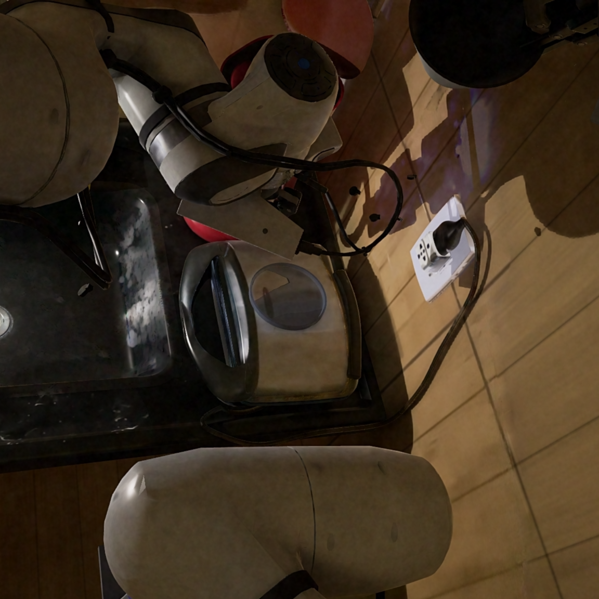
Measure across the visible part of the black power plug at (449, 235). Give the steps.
Physical size ≈ 3.3 cm
Edge pixels: (440, 223), (456, 246)
Size in the image = sqrt((456 - 440)^2 + (246 - 223)^2) = 28 px
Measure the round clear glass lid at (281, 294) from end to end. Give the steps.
Physical size ≈ 10.3 cm
Edge pixels: (250, 284), (325, 309)
Size in the image = sqrt((325 - 250)^2 + (309 - 284)^2) = 79 px
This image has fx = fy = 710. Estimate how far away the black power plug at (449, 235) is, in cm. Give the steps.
Distance = focal length * physical size / size in the image = 710 * 3.3 / 28 = 83.7 cm
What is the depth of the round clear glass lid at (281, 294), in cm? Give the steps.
Distance = focal length * physical size / size in the image = 710 * 10.3 / 79 = 92.6 cm
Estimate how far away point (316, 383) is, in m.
0.90
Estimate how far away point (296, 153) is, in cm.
69.3
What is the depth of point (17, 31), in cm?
37.9
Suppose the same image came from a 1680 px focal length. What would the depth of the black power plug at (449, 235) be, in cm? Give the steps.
Distance = focal length * physical size / size in the image = 1680 * 3.3 / 28 = 198.0 cm
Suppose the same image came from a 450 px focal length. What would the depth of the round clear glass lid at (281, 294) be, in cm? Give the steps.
Distance = focal length * physical size / size in the image = 450 * 10.3 / 79 = 58.7 cm
